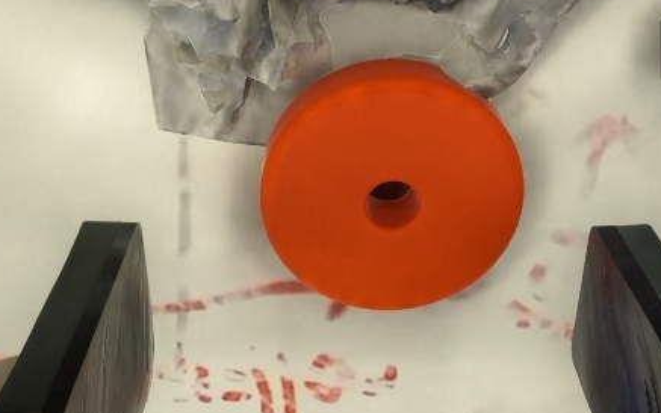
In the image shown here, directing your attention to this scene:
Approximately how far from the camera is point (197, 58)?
0.119 metres

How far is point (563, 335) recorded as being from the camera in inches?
5.74

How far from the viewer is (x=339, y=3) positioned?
0.387ft

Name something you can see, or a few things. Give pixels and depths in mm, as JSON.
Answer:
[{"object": "orange disc", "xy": [368, 239], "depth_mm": 125}]

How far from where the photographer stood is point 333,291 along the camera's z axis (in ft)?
0.425

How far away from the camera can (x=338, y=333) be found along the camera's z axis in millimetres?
145

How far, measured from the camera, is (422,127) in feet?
0.384

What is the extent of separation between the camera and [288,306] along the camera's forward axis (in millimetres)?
142

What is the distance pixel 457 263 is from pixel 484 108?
24mm

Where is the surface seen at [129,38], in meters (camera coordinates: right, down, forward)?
(-0.028, -0.023, 0.121)

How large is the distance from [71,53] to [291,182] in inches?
1.41

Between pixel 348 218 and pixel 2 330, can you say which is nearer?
pixel 348 218

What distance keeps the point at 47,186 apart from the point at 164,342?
0.033m

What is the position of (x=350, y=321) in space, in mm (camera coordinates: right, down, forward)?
(3, 19, 144)

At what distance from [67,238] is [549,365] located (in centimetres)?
8.2

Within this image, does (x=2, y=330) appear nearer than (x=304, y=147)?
No

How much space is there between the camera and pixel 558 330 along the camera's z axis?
145mm
